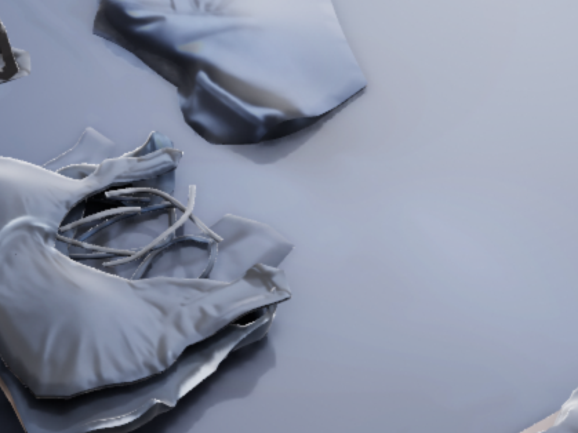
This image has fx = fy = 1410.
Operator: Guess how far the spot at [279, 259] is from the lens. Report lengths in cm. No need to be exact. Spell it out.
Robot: One hundred thirty centimetres.
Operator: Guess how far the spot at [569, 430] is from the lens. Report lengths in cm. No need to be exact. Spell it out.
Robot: One hundred eight centimetres.
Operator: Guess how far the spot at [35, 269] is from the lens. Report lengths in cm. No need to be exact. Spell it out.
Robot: One hundred eighteen centimetres.
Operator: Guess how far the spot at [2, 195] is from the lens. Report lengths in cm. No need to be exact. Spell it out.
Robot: One hundred twenty-two centimetres.
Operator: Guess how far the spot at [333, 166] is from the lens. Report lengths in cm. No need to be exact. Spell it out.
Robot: One hundred thirty-eight centimetres.
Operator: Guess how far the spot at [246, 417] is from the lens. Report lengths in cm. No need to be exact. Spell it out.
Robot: One hundred nineteen centimetres.
